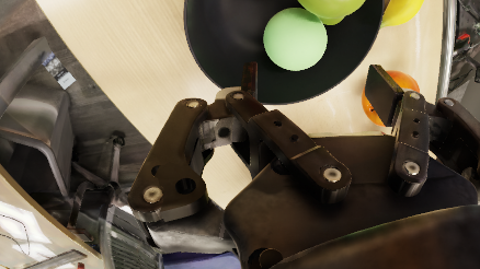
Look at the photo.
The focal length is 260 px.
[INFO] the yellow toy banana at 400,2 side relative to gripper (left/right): Right.
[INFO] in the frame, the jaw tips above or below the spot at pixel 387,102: Above.
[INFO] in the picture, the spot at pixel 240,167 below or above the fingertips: Below.
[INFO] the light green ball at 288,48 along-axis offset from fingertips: 6.3cm.
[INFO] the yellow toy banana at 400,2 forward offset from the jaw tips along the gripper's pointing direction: 12.5cm.
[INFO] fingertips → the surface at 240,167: 26.4cm.
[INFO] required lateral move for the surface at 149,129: Left.
